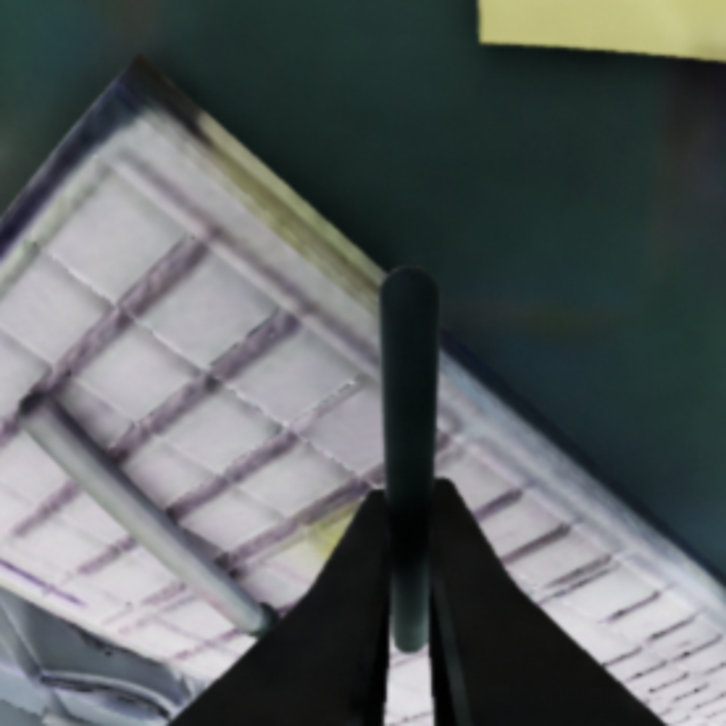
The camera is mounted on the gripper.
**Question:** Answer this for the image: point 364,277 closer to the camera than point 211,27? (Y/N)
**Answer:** N

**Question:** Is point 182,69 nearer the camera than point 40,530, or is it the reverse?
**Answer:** point 182,69

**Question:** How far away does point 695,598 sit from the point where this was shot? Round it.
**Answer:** 19 cm

